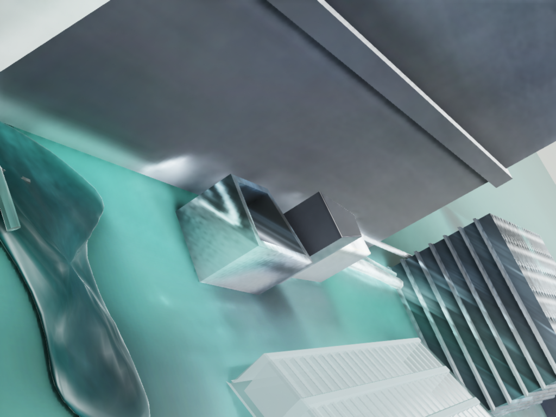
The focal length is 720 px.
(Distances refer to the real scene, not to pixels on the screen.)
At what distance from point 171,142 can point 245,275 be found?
0.344 feet

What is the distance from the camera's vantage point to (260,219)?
527 millimetres

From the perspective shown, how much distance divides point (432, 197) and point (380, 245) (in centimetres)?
9.0

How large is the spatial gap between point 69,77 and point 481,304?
52.0 centimetres

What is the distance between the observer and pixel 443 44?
48.3cm

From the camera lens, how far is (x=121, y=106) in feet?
1.40

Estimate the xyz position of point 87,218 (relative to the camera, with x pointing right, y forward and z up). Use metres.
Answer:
(-0.108, 0.411, -0.006)

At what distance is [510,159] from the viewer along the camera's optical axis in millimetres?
684

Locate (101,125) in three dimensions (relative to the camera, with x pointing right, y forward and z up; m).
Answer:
(-0.107, 0.437, 0.050)

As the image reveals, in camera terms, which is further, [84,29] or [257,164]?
[257,164]

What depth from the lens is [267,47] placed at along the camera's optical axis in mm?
423

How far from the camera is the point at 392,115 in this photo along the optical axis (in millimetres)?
538

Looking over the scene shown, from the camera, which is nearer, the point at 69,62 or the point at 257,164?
the point at 69,62

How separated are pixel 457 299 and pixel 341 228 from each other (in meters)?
0.30

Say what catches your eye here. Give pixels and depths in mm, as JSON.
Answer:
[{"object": "small open box", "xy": [235, 238], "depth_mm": 477}]

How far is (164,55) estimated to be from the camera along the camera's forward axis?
0.40 m

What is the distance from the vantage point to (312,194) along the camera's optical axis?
0.61 meters

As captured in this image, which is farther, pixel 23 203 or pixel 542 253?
pixel 542 253
